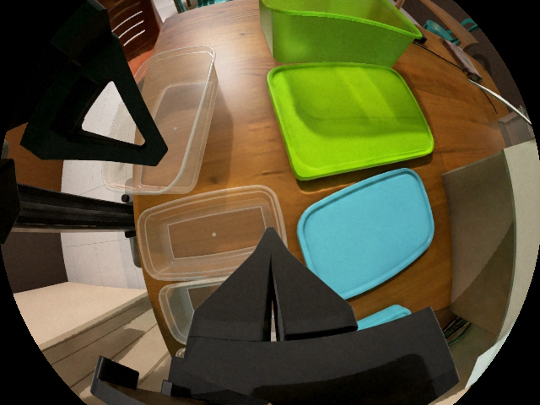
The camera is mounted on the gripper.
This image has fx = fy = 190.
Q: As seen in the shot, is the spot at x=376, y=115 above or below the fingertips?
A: In the shot, the spot at x=376, y=115 is above the fingertips.
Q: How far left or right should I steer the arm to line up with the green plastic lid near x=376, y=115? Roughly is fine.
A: The sideways correction needed to align the end effector with the green plastic lid near x=376, y=115 is 14 centimetres to the right.
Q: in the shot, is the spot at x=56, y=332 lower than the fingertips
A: Yes.
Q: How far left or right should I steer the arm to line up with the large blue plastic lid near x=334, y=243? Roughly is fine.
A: The sideways correction needed to align the end effector with the large blue plastic lid near x=334, y=243 is 7 centimetres to the right.
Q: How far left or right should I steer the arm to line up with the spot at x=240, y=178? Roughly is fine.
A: The sideways correction needed to align the end effector with the spot at x=240, y=178 is 3 centimetres to the left.
